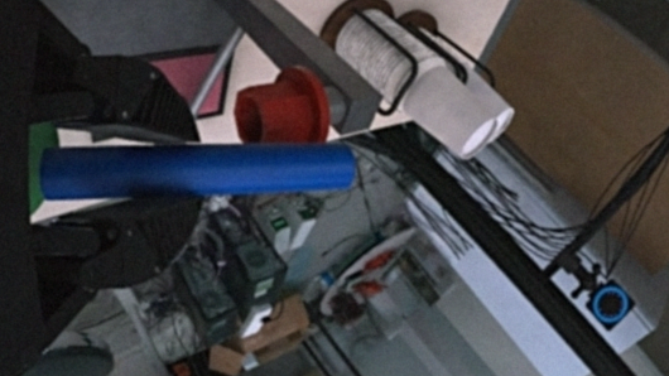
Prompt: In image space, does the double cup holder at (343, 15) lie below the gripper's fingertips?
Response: No.

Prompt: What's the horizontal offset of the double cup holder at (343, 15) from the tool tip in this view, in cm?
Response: About 3.9cm to the right, I think.

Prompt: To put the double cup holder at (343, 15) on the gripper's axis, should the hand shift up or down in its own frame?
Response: The gripper should go up.

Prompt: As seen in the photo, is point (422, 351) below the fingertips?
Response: Yes.

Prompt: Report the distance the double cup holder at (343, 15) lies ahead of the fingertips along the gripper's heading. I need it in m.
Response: 0.277m forward.

